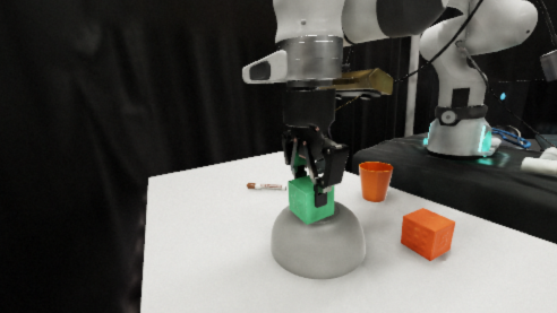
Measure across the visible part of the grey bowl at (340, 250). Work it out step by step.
Actual size: about 15.6 cm
Edges: (270, 246), (364, 237)
Apparent size = sqrt((364 - 270)^2 + (246 - 237)^2) = 94 px
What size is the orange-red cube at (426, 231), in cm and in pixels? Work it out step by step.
Actual size: about 7.8 cm
Edges: (417, 253), (435, 212)
Apparent size = sqrt((435 - 417)^2 + (253 - 212)^2) = 45 px
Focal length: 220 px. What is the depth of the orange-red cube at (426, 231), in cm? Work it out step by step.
Distance = focal length * actual size / apparent size = 220 * 7.8 / 45 = 38.1 cm
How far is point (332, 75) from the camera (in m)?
0.267
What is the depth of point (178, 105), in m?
1.023
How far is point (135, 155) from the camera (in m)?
0.965
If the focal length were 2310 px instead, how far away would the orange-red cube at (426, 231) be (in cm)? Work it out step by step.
Distance = focal length * actual size / apparent size = 2310 * 7.8 / 45 = 400.4 cm
